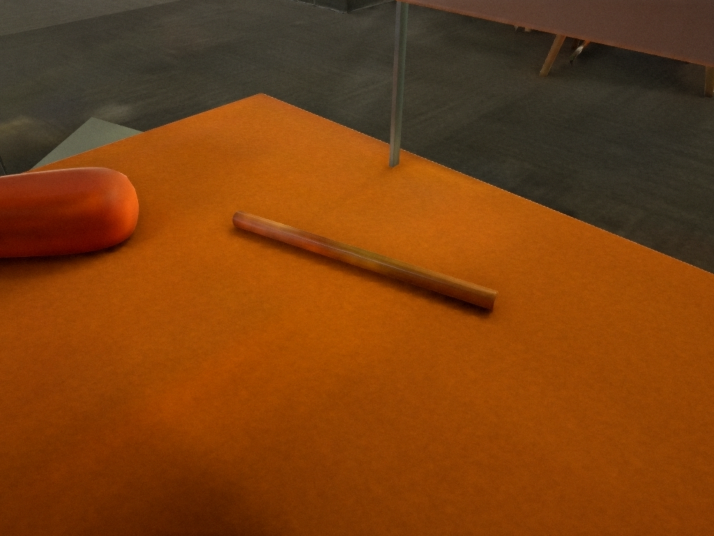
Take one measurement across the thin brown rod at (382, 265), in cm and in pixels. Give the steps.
True span ≈ 12.9 cm
Edges: (232, 218), (497, 301)
Apparent span = √((497 − 232)² + (301 − 218)²) = 278 px
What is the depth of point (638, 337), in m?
0.218
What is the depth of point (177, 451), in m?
0.177
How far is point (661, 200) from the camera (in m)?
1.384
